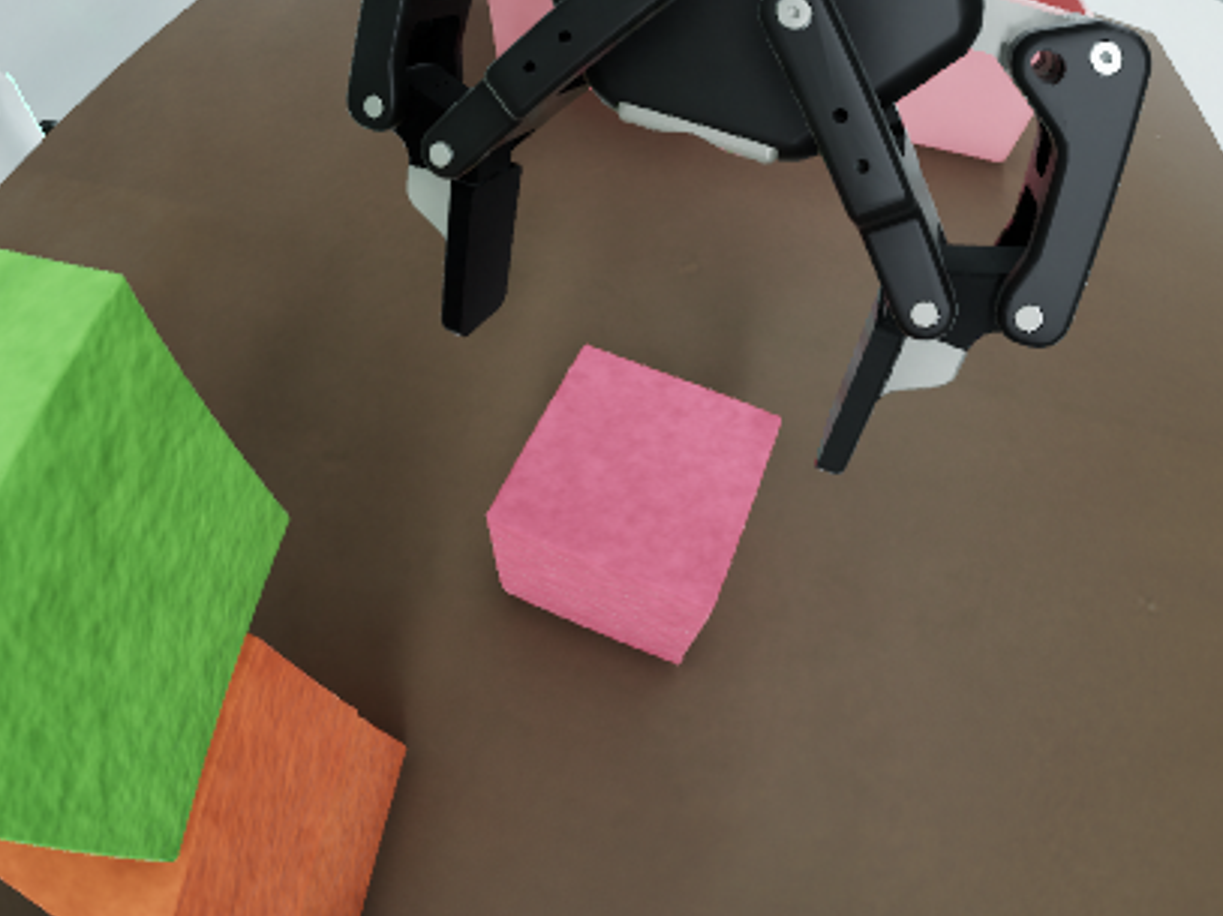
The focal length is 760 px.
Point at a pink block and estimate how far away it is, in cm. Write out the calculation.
Position in the image: (623, 454)
Edges: (518, 456), (735, 543)
Size in the image = √((735 - 518)² + (543 - 456)²) = 234 px
Real size ≈ 6.1 cm
Depth = focal length · real size / size in the image = 760 · 6.1 / 234 = 19.8 cm
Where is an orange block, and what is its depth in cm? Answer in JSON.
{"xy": [265, 866], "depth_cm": 10.4}
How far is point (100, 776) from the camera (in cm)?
6.3
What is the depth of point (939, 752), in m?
0.213
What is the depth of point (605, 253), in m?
0.328
